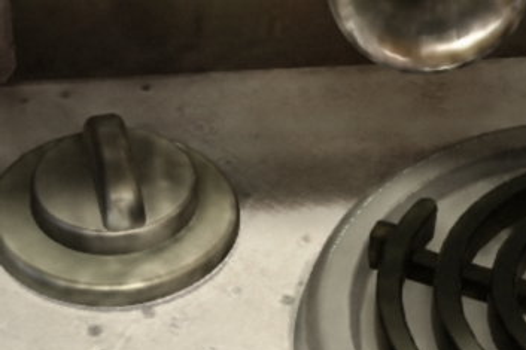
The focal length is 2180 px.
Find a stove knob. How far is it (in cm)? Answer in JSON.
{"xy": [82, 189], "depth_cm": 46.0}
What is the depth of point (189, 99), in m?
0.504
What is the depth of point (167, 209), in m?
0.458
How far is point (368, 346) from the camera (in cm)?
44.6
